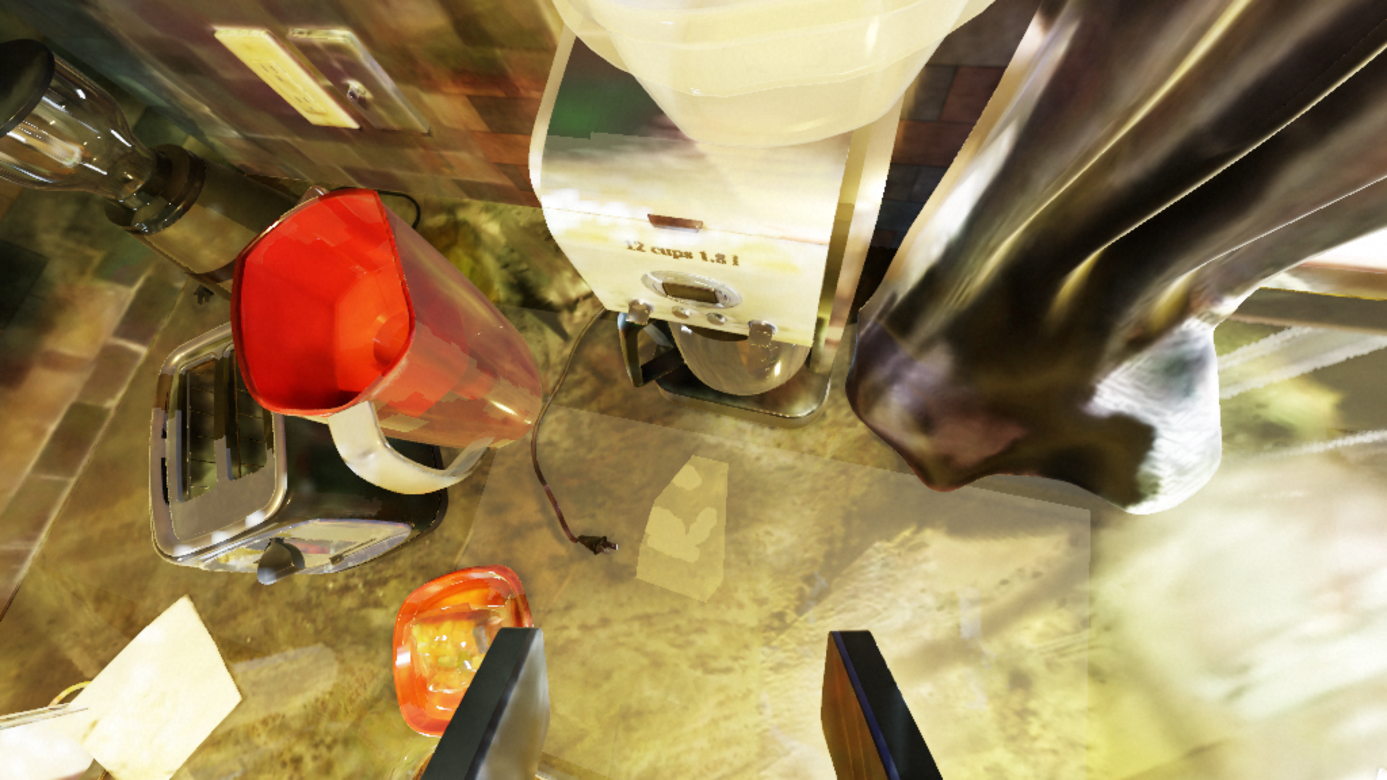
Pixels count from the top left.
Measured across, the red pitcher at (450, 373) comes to 7.4 inches.
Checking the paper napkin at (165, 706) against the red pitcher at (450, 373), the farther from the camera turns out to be the paper napkin.
